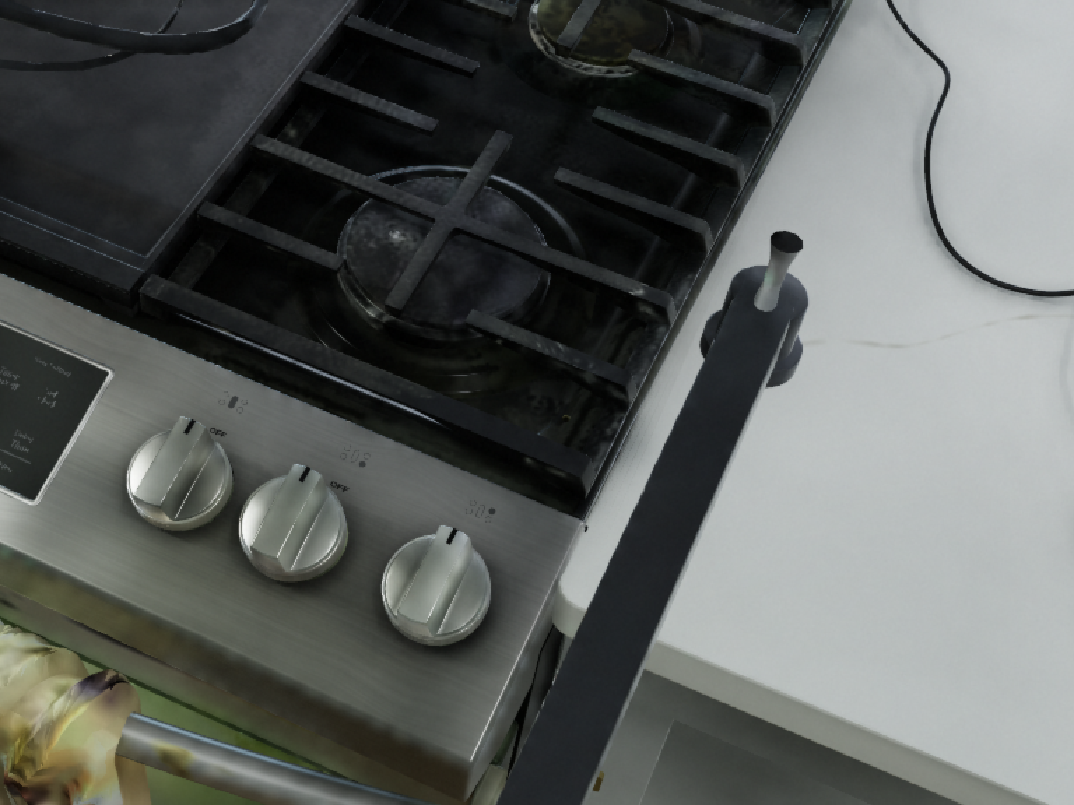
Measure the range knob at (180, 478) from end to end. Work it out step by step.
Actual size ≈ 5.1 cm
Edge pixels: (137, 509), (222, 449)
Apparent size = √((222 - 137)² + (509 - 449)²) = 104 px
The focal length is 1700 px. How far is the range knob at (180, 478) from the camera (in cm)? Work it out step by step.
Depth = focal length · actual size / apparent size = 1700 · 5.1 / 104 = 83.4 cm
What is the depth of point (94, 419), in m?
0.880
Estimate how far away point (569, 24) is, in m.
1.039
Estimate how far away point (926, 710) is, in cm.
80.4
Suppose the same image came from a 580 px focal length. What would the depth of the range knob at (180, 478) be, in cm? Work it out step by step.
Depth = focal length · actual size / apparent size = 580 · 5.1 / 104 = 28.4 cm
